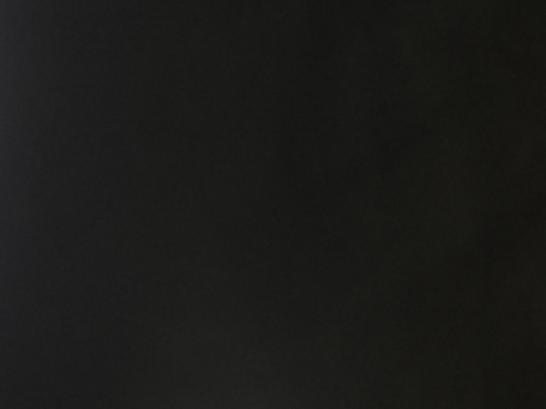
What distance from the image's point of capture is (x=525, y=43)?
5.0cm

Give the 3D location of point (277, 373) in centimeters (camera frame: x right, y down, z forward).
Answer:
(0.0, 0.7, 4.9)

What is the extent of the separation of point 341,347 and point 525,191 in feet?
0.033

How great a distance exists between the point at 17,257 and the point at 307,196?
0.45 inches

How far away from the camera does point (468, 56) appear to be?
0.049 m

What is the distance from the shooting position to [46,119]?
46 millimetres

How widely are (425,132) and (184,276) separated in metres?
0.011

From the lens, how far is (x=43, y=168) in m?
0.047

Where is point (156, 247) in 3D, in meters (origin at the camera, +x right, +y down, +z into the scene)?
(-0.004, 0.002, 0.047)

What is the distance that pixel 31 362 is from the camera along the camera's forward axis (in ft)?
0.159

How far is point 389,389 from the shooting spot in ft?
0.164

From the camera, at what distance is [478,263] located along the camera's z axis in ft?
0.165

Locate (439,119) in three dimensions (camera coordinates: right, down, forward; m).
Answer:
(0.007, -0.003, 0.049)

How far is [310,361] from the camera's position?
4.9 cm

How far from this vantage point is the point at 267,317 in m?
0.048
